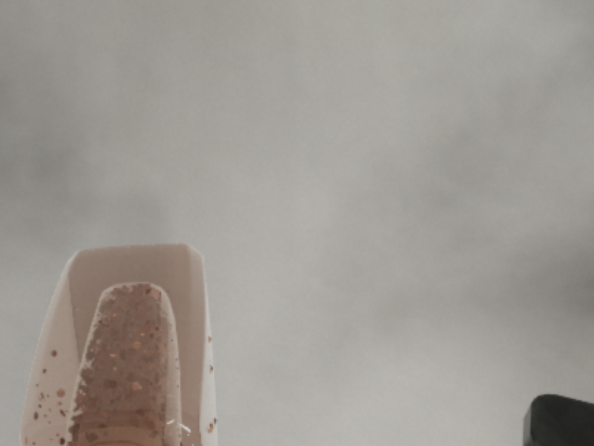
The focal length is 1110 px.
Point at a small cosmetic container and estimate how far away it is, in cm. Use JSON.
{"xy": [141, 381], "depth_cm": 12.0}
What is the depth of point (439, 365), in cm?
19.2
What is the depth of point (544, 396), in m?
0.146
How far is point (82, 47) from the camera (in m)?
0.165
